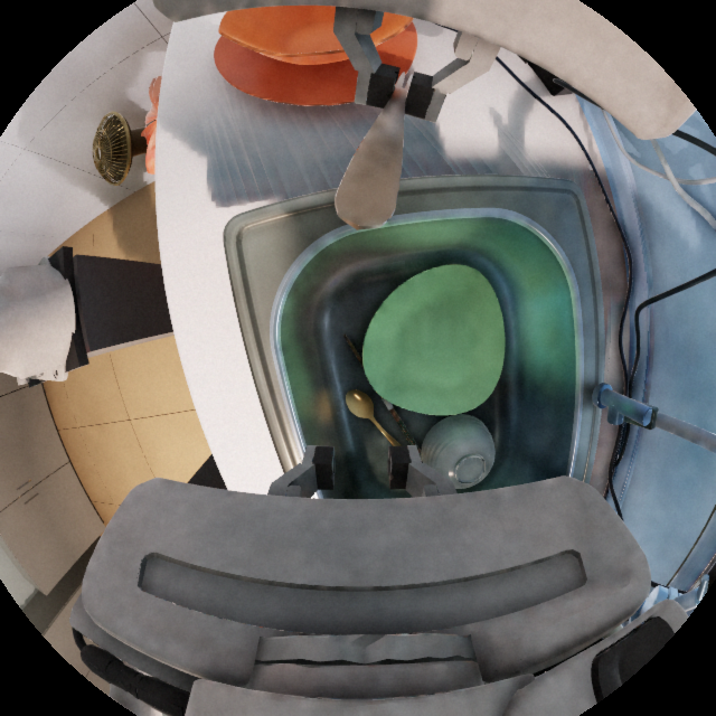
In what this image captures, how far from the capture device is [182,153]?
22.6 cm

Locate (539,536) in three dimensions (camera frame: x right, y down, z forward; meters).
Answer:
(0.062, 0.061, 0.072)

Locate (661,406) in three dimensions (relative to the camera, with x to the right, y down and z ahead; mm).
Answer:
(413, 66, 234)

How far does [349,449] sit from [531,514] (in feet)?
1.350

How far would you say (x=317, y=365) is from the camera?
0.404 m

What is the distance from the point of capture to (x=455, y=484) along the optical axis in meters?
0.425

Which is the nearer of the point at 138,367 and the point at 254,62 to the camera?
the point at 254,62

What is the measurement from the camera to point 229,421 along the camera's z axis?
0.286 metres

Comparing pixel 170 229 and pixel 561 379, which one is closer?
pixel 170 229

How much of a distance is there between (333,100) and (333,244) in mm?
150

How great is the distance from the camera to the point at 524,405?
42.1 cm

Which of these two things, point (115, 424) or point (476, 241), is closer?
point (476, 241)

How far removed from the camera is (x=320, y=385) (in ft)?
1.326

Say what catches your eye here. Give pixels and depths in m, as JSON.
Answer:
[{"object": "green plate", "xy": [429, 316], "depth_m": 0.428}, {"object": "gold spoon", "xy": [359, 405], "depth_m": 0.469}, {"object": "floor fan", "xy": [128, 143], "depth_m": 0.467}]

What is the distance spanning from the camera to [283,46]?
17.9cm

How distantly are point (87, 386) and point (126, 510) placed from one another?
1.857 m

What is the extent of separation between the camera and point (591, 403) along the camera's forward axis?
11.42 inches

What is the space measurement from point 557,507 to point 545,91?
46.4 cm
